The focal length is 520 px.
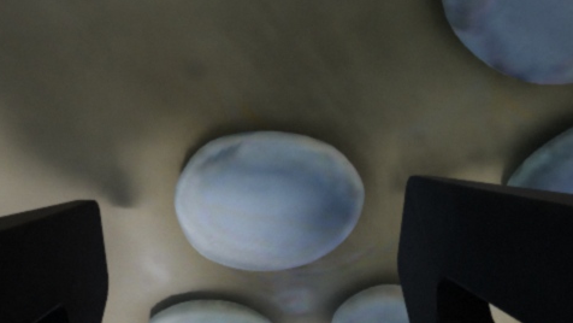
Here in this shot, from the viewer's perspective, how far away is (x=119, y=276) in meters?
0.094

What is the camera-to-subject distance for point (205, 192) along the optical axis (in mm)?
69

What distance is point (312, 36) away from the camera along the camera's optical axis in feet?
0.200

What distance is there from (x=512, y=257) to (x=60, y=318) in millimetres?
45

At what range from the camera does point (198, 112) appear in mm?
68

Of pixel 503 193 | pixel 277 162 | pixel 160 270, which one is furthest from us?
pixel 160 270

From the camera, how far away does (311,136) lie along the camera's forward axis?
72mm

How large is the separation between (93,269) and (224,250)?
21 millimetres

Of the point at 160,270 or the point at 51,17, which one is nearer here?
the point at 51,17

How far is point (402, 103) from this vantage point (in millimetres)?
69

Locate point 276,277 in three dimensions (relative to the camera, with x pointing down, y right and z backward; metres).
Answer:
(0.022, -0.002, -0.097)

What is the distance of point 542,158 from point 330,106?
30mm

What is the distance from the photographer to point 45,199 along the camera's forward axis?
0.078 m

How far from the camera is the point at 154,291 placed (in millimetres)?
98

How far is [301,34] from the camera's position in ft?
0.198

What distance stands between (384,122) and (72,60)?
0.041m

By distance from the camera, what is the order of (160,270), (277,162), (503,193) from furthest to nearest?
(160,270) > (277,162) > (503,193)

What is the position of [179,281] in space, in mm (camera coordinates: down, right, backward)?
(22, -20, -96)

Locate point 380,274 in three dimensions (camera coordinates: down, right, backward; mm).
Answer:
(21, 17, -98)

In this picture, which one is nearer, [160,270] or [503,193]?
[503,193]

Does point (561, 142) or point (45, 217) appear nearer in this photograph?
point (45, 217)
